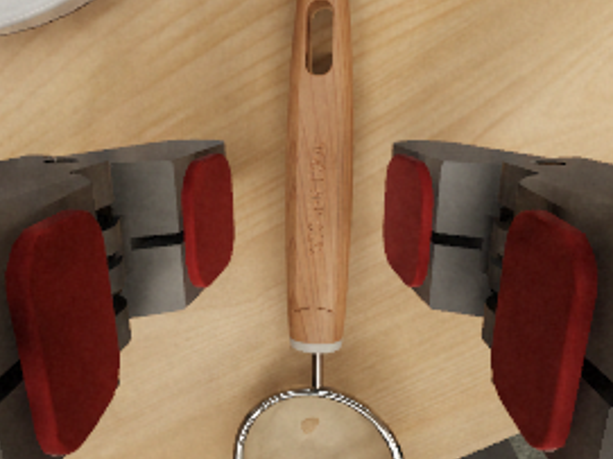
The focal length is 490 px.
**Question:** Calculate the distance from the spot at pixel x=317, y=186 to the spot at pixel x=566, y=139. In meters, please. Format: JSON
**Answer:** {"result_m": 0.093}

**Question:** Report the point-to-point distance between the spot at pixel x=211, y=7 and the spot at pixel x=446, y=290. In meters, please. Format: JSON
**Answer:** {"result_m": 0.121}

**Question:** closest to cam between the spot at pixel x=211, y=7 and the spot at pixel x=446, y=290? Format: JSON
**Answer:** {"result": "spot at pixel x=446, y=290"}

